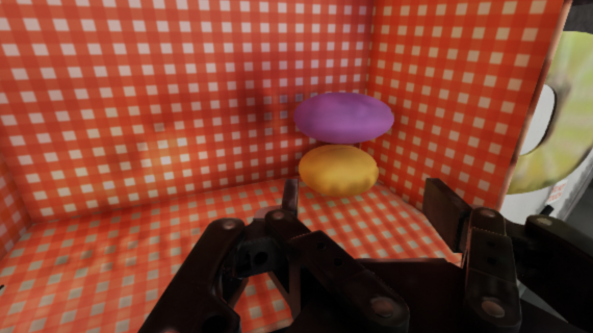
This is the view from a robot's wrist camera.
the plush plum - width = 2.9 cm.
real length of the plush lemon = 5.2 cm.
